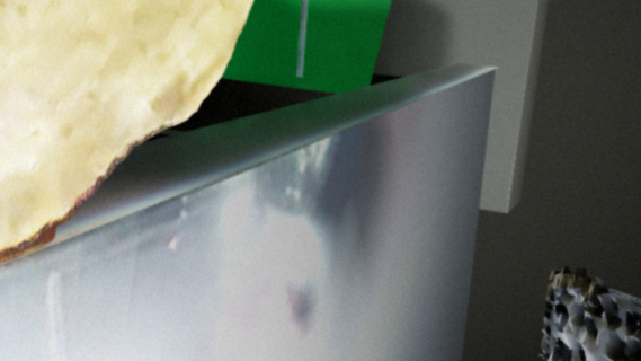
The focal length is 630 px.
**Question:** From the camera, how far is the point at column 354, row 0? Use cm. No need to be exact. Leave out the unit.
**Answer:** 201

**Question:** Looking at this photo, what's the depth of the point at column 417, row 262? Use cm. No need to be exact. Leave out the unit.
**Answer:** 143

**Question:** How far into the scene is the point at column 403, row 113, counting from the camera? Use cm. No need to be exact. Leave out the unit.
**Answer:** 114

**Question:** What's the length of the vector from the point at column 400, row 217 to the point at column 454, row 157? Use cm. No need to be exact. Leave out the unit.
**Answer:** 53

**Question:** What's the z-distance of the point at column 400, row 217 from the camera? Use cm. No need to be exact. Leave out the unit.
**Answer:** 123

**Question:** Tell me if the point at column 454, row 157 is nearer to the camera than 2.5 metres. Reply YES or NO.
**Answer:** YES

